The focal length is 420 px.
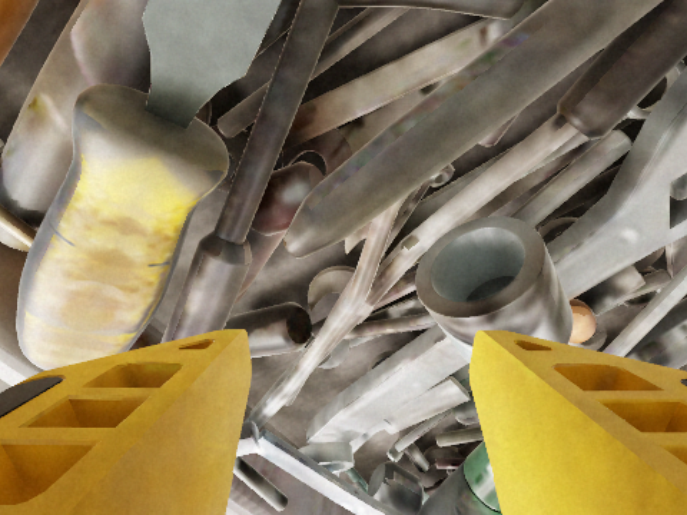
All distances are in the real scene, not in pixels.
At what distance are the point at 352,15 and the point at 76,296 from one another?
0.340 feet

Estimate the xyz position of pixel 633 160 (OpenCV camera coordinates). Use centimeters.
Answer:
(8.6, -2.9, 12.5)

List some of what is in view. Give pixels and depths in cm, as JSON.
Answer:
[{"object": "flat file", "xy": [122, 180], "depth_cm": 8.5}]

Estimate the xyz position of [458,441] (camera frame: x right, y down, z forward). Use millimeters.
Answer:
(59, 93, 214)

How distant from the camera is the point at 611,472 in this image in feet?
0.16

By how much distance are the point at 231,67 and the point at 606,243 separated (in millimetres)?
123

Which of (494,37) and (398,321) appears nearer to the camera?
(494,37)

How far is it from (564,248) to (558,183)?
0.02 m

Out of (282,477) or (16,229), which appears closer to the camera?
(16,229)

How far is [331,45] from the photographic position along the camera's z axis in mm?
113

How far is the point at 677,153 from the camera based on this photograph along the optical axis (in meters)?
0.12

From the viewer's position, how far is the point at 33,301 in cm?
10.1

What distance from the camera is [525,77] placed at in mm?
83

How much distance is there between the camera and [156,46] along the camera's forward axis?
78mm

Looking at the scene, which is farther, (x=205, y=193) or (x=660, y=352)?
(x=660, y=352)

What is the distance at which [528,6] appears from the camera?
111 mm

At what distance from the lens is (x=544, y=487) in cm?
6.3

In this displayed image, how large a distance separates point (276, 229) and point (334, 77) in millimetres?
49
